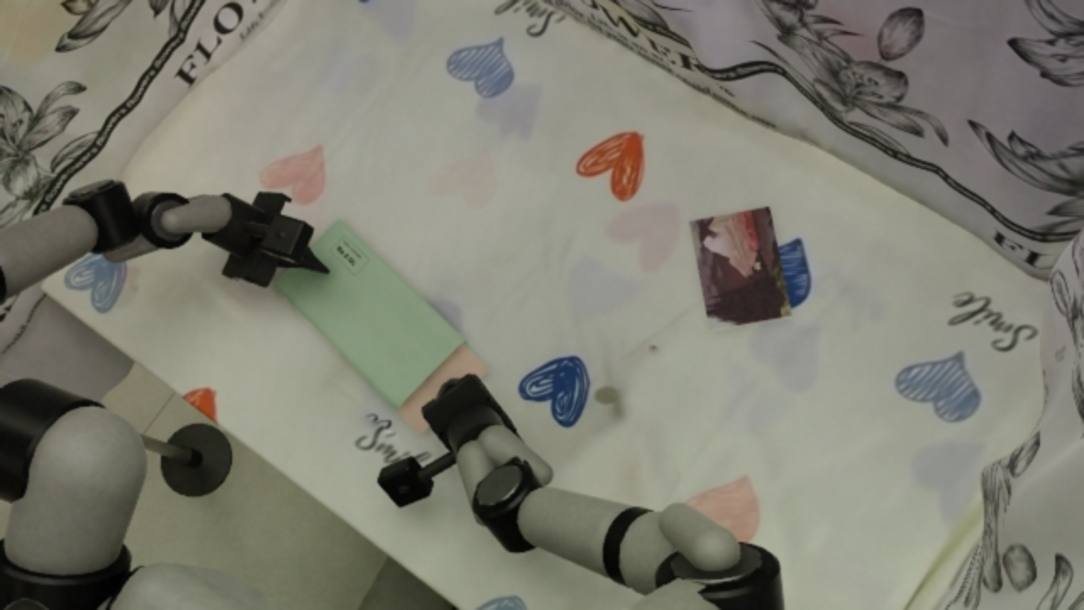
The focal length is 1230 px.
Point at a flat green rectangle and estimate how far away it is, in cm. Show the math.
Position in the image: (383, 329)
Opposite edges: (339, 352), (407, 284)
Apparent span = sqrt((407 - 339)^2 + (352 - 284)^2) = 96 px
Real span ≈ 10.6 cm
Distance from the camera = focal length * real span / apparent span = 1230 * 10.6 / 96 = 135.8 cm
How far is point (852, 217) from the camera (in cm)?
133.3
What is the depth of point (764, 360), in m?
1.31
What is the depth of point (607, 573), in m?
0.98
